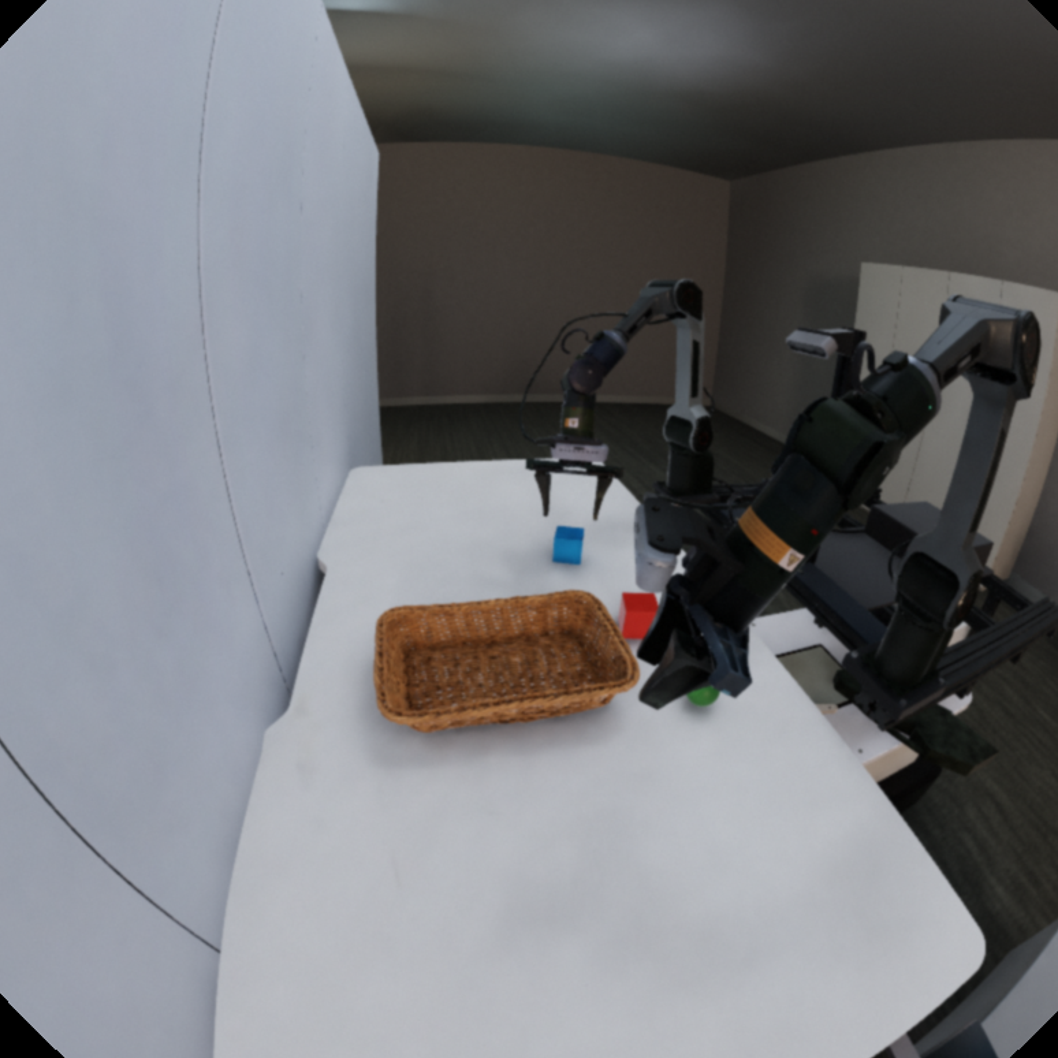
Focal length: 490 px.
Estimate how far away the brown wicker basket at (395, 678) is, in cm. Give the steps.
True span ≈ 30.0 cm
Edges: (373, 673), (630, 648)
Span in the image = √((630 − 373)² + (673 − 648)²) = 258 px
Distance from the camera = focal length × true span / span in the image = 490 × 30.0 / 258 = 57.0 cm
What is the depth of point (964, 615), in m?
0.400
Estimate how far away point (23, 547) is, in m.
0.157
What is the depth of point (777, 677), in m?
0.608
